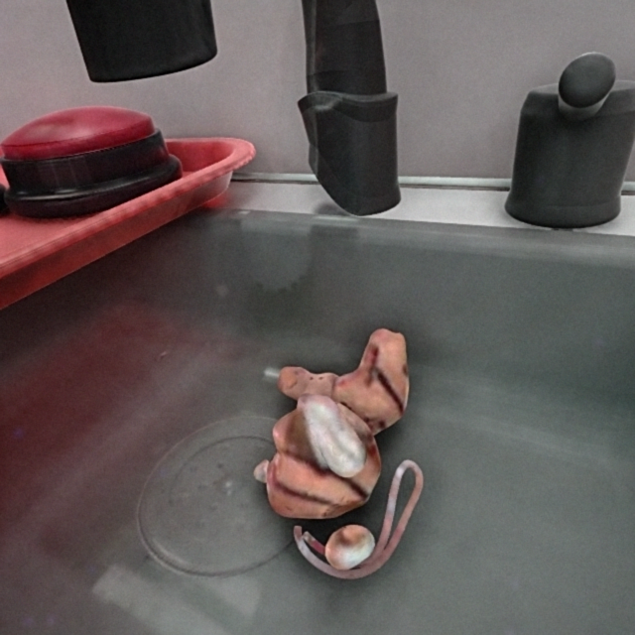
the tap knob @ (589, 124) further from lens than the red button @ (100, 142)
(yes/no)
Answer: No.
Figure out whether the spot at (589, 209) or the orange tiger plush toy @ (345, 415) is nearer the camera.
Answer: The orange tiger plush toy @ (345, 415).
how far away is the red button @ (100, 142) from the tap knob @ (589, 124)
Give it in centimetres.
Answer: 19.5 centimetres.
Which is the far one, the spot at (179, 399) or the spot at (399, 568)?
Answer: The spot at (179, 399).
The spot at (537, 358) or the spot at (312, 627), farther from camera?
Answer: The spot at (537, 358).
